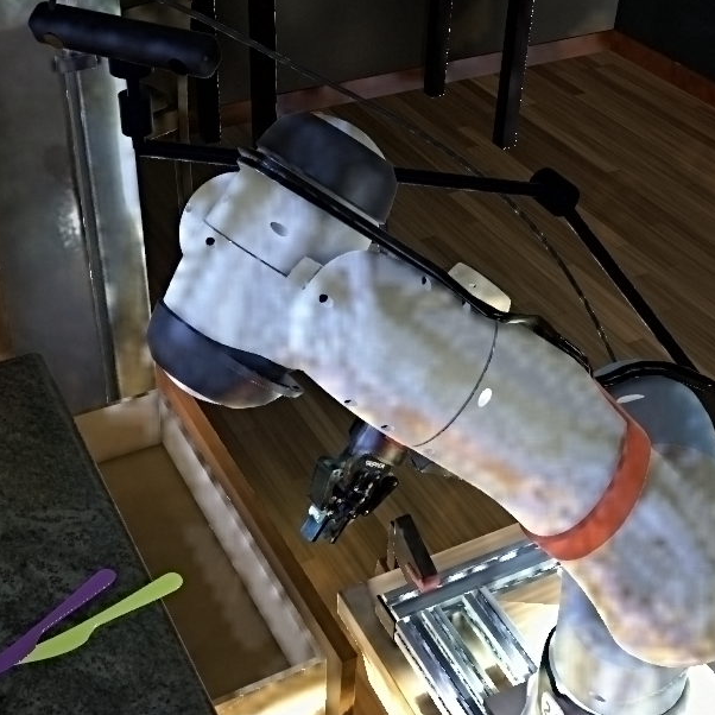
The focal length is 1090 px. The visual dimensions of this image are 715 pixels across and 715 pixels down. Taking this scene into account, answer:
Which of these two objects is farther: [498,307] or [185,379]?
[498,307]

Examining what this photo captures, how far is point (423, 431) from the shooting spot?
693mm

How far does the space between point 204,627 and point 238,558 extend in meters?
0.089

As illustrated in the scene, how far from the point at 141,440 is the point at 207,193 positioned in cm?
69.3

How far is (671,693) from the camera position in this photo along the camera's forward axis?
0.862 m

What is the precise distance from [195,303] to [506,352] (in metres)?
0.209

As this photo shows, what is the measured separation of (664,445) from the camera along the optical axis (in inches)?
29.87

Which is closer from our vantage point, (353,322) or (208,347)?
(353,322)

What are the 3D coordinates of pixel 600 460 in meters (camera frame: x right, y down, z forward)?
(0.156, 0.066, 0.704)

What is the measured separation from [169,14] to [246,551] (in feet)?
6.325

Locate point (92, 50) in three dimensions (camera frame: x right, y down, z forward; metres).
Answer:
(-0.221, -0.255, 0.894)

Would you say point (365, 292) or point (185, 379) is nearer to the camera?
point (365, 292)

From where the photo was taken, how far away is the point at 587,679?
0.861 meters

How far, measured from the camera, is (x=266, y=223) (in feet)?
2.345

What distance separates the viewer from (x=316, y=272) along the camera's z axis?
70.4 centimetres

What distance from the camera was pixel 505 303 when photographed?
118.1 cm

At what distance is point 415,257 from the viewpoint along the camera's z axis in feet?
2.265
